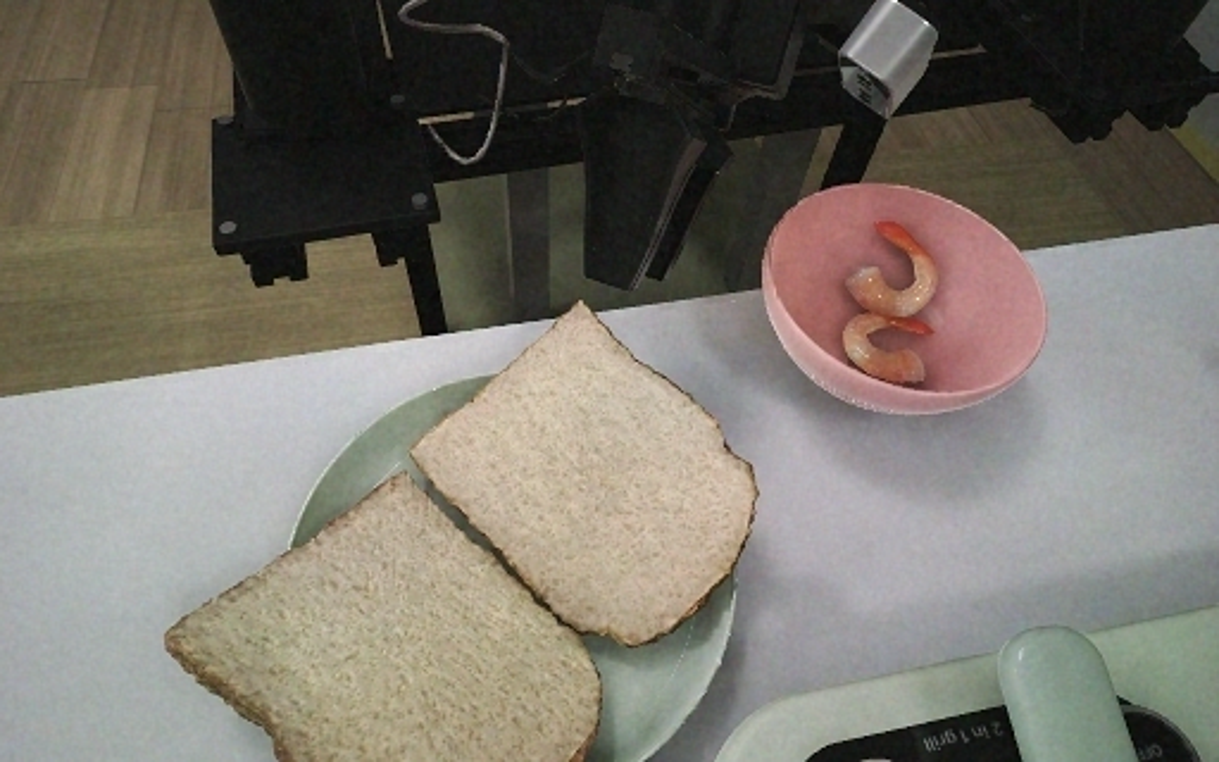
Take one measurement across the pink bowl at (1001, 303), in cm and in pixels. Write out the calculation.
Real size: about 13.5 cm
Edge pixels: (764, 298), (1045, 298)
Size in the image = 1045 - 764 = 281 px
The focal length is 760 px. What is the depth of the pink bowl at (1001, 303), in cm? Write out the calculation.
Distance = focal length * real size / size in the image = 760 * 13.5 / 281 = 36.5 cm
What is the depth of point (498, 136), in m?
0.539
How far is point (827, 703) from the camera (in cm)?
24.8
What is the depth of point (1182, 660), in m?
0.264
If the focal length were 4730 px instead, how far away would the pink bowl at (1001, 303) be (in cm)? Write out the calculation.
Distance = focal length * real size / size in the image = 4730 * 13.5 / 281 = 227.2 cm
